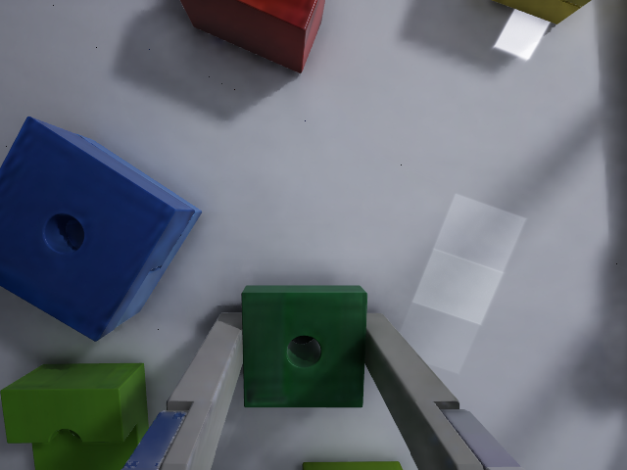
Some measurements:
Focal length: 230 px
**Say the depth of the blue square block located at (117, 242). Tell me briefly.**
Somewhere near 8.6 cm.

**Is the dark green square block located at (338, 362) more remote from the camera than point (579, 199)? Reply YES or NO.**
NO

**Check which of point (129, 163) and point (461, 260) is farther from the camera. Answer in a sentence.**
Point (461, 260), it's more distant.

**Camera distance of point (318, 230)? Tell me briefly.**
Looks like 12.7 cm.

**Order point (219, 8) and point (558, 260) by distance to the camera: which is closest? Answer in a sentence.**
That's point (219, 8).

